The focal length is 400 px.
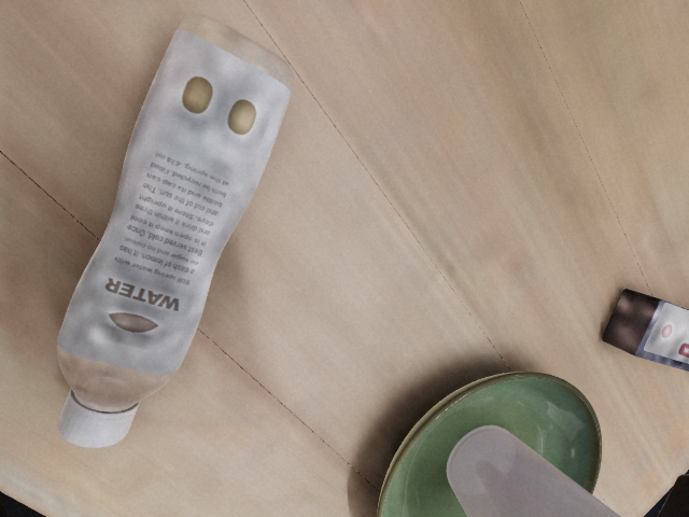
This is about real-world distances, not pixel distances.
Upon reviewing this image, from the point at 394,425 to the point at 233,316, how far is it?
156 millimetres

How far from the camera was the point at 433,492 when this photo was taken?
0.328 metres

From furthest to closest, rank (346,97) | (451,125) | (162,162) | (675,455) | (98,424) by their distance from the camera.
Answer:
(675,455) → (451,125) → (346,97) → (98,424) → (162,162)

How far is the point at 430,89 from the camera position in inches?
10.20

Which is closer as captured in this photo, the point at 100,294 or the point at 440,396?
the point at 100,294

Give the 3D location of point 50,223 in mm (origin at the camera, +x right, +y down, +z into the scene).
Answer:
(-156, -19, 212)

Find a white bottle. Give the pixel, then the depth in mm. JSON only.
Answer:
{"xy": [144, 340], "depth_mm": 185}

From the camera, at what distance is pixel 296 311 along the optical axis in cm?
26.6

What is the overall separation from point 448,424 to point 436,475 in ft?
0.153

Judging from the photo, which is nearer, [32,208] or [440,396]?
[32,208]

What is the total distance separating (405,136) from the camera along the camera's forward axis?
26.1 centimetres

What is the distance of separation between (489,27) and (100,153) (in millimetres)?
249

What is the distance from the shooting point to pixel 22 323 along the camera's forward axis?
219mm

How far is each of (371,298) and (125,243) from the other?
0.160 metres

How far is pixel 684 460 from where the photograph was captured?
1.458 ft

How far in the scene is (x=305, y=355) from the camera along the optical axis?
0.275 m

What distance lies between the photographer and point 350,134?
0.820 feet

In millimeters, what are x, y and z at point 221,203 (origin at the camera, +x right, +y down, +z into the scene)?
(-56, -25, 183)
